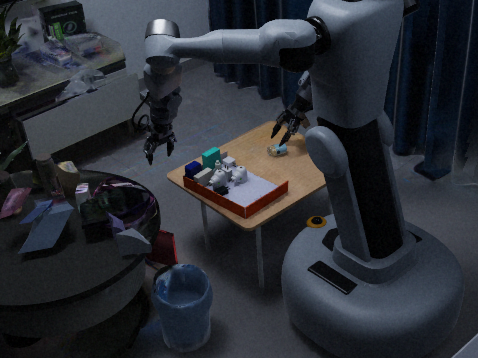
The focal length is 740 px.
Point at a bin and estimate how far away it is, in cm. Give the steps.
Location: (179, 306)
Edges: (182, 264), (182, 351)
Size in the image = 351 - 264 = 87 px
Real size ≈ 29.5 cm
Depth = focal length × real size / size in the image = 740 × 29.5 / 87 = 250.9 cm
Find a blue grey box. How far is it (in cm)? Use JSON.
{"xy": [52, 223], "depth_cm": 225.8}
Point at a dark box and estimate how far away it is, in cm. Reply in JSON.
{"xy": [74, 11], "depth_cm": 331.6}
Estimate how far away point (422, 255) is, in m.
2.505
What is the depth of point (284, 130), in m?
2.968
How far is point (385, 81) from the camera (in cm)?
215.2
